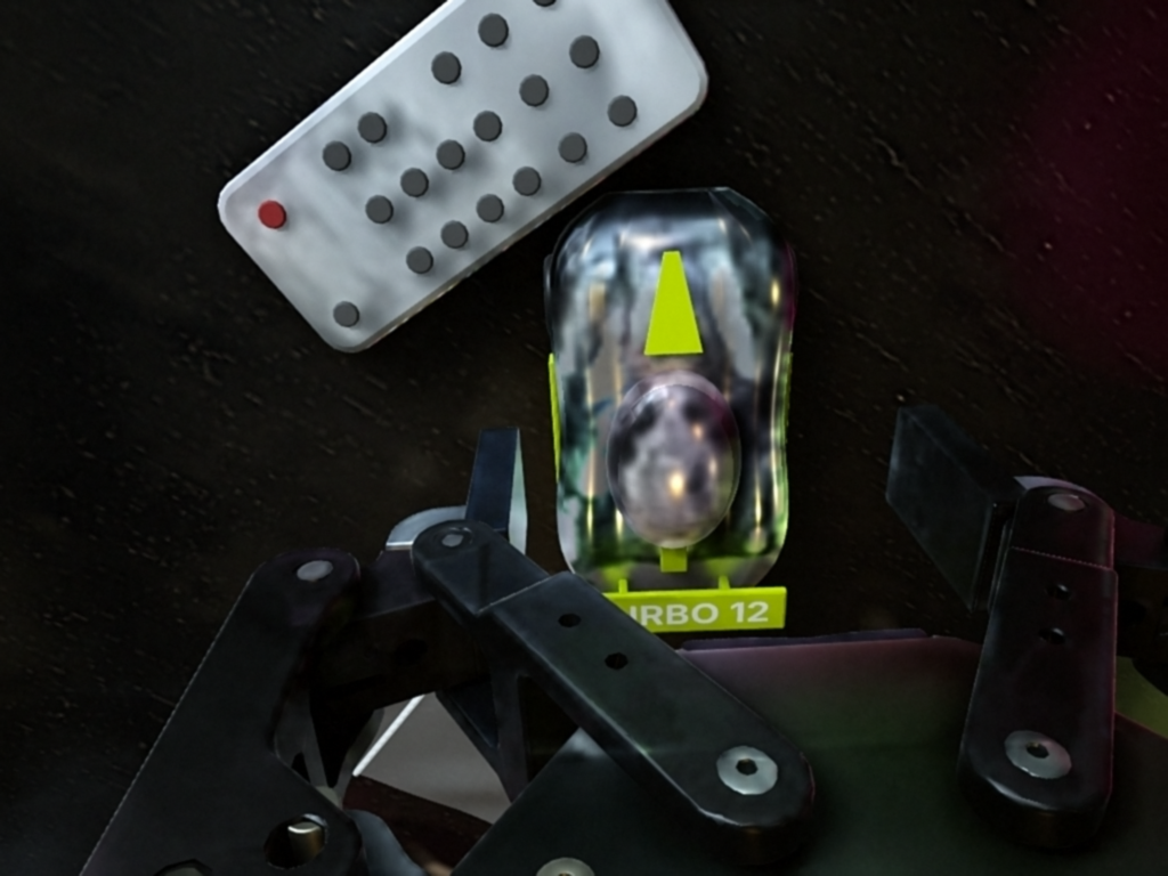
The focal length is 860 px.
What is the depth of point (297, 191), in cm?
17.6
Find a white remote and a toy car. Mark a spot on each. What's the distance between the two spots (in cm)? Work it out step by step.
White remote: pixel (495, 89), depth ≈ 16.7 cm
Toy car: pixel (666, 525), depth ≈ 18.7 cm
Difference in the image plane ≈ 9.4 cm
Depth difference = 18.7 − 16.7 = 2.0 cm
Total distance = √(difference in the image plane² + depth difference²) = √(9.4² + 2.0²) = 9.6 cm
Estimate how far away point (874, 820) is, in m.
0.081
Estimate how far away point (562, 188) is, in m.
0.176
